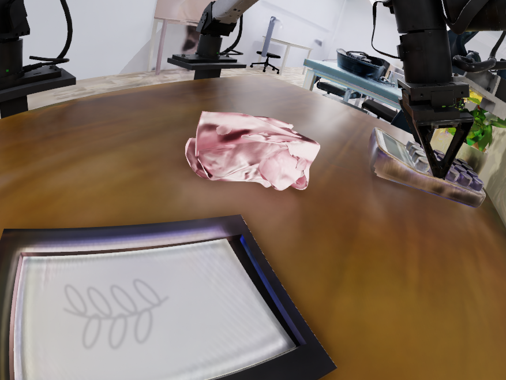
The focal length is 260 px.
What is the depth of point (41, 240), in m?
0.088
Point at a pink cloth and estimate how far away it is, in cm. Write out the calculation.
Location: (283, 162)
Endpoints: (188, 140), (313, 159)
Size in the image = √((313 − 188)² + (159 − 140)²) = 126 px
Actual size ≈ 10.7 cm
Distance from the camera = focal length × actual size ÷ size in the image = 260 × 10.7 ÷ 126 = 22.1 cm
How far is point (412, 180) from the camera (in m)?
0.250
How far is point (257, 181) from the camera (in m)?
0.221
